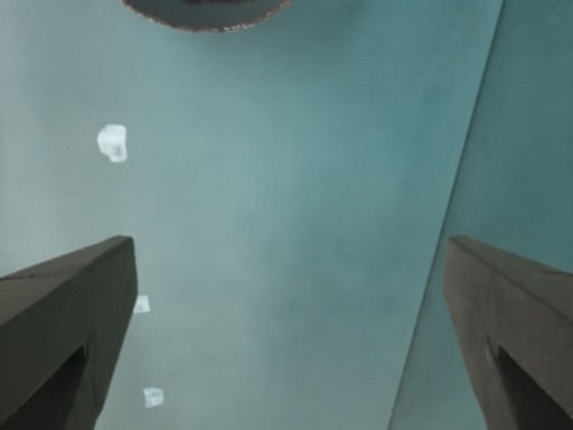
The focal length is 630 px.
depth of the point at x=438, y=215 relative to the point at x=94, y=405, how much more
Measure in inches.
8.1
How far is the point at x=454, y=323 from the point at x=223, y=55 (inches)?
6.7
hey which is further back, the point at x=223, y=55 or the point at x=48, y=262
point at x=223, y=55
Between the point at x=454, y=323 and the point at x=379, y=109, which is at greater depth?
point at x=379, y=109
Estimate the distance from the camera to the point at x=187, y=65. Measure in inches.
10.0
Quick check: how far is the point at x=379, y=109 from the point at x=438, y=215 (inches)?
2.6
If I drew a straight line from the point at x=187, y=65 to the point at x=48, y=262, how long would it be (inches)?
6.6
